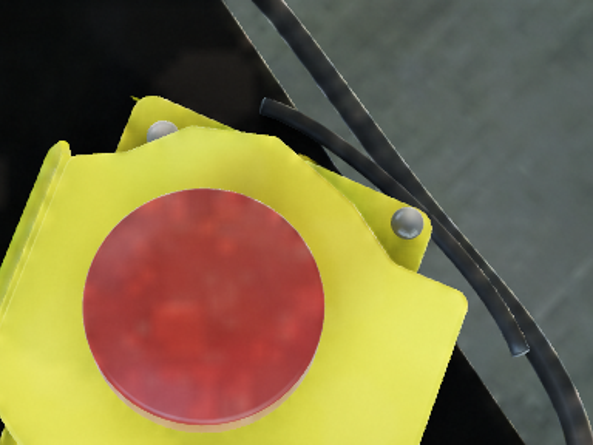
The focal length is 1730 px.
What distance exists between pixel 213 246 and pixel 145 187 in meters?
0.04

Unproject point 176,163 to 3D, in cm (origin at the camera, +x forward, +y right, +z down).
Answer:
(31.5, -2.2, -1.1)

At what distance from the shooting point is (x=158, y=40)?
38.0cm

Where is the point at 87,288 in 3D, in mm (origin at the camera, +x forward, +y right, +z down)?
(277, -33, 11)

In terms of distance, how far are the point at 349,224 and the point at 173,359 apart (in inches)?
2.18

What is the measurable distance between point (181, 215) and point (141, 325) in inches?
0.76

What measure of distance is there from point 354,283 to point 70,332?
5.1cm

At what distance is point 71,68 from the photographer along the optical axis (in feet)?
1.24

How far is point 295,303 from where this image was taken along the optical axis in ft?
0.90

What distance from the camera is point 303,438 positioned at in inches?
11.93

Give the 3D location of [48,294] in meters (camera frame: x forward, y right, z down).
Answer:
(0.308, -0.044, 0.013)

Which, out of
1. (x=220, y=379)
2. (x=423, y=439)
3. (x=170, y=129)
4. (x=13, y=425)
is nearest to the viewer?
(x=220, y=379)

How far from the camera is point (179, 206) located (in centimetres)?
28.0

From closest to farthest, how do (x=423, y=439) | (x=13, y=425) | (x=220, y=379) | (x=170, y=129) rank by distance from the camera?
(x=220, y=379), (x=13, y=425), (x=170, y=129), (x=423, y=439)

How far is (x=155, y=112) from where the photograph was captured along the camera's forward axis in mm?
330

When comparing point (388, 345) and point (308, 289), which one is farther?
point (388, 345)

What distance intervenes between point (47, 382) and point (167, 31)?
10.5 centimetres

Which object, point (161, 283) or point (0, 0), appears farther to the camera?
point (0, 0)

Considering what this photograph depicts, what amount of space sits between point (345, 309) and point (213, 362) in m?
0.04

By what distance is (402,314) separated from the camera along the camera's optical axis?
30.9cm

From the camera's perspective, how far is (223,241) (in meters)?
0.28

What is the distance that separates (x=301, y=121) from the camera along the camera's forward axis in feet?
1.23

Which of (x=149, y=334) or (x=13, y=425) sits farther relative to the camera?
(x=13, y=425)
